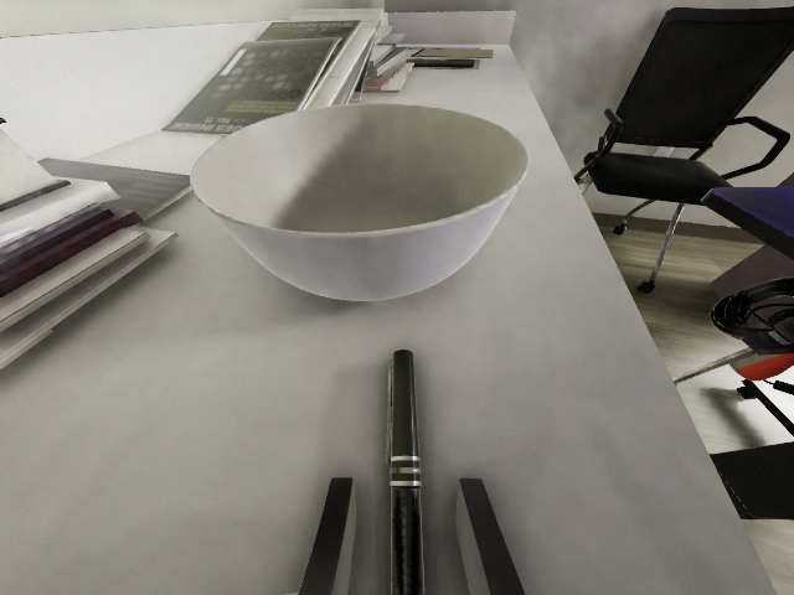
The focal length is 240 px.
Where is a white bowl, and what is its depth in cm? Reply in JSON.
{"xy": [381, 205], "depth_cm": 20.8}
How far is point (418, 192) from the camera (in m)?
0.207
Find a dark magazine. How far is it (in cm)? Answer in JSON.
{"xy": [318, 29], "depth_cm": 46.0}
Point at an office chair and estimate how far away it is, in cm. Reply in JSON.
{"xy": [727, 56], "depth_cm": 92.3}
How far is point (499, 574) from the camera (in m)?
0.053
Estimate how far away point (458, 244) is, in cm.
9.8
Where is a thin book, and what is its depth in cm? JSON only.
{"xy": [40, 213], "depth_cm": 14.1}
